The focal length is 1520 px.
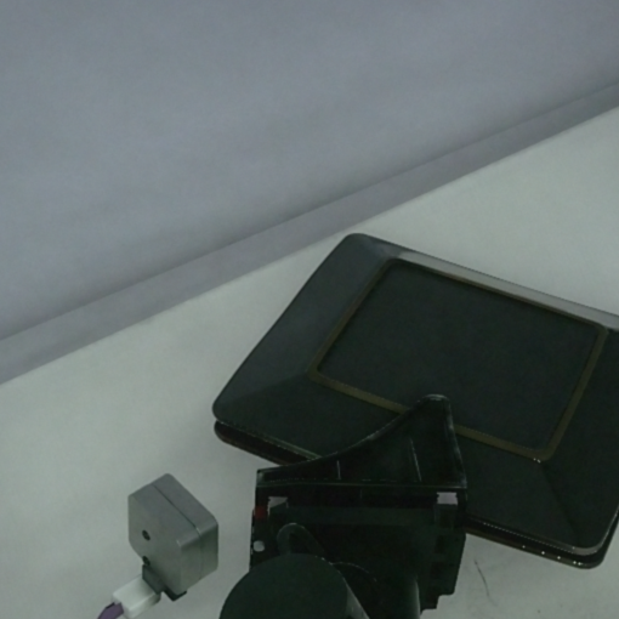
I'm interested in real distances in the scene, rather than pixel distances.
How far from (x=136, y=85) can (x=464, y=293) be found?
8.92 inches

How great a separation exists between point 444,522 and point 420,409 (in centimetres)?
9.1

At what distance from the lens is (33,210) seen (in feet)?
2.901

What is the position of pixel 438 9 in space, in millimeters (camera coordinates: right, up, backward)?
(74, 172, -874)

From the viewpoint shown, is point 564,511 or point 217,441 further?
point 217,441

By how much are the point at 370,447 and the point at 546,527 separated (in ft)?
0.312

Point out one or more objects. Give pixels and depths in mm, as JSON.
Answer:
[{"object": "square plate", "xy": [322, 374], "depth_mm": 811}]

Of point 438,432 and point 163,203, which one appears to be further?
point 163,203

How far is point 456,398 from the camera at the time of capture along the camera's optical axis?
808mm

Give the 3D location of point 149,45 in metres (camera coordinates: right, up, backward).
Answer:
(-0.083, 0.137, -0.792)

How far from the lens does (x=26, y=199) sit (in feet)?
2.857

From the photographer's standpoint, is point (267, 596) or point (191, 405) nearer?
point (267, 596)

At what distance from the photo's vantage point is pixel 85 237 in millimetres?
935

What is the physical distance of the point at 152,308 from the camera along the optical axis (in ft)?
3.304

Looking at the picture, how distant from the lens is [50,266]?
3.111ft

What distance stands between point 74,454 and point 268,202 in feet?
0.673

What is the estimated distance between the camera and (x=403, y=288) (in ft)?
2.912

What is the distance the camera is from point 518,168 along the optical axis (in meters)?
1.024
